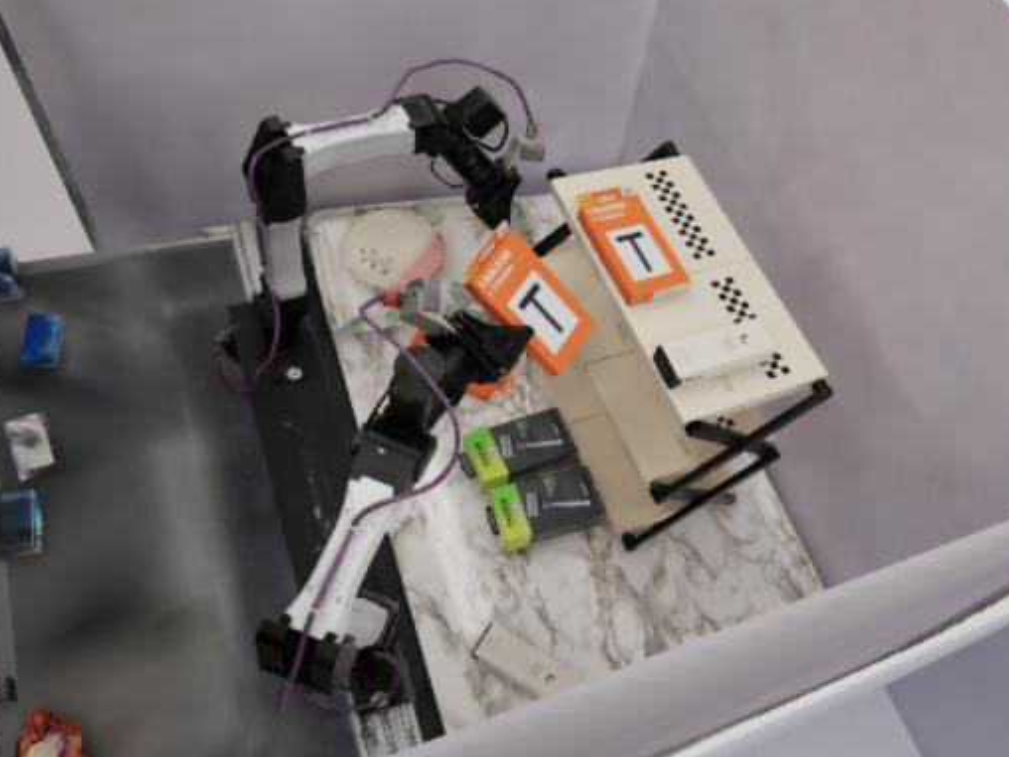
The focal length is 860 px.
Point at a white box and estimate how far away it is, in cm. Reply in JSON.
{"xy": [686, 370], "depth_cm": 116.2}
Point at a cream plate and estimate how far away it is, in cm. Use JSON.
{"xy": [388, 257], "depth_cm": 171.9}
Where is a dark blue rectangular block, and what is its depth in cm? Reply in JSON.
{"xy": [22, 511], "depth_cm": 132.2}
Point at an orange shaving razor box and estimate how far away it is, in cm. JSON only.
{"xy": [555, 318], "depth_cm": 116.2}
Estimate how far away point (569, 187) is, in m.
1.333
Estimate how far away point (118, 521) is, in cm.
136.0
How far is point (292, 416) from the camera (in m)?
1.512
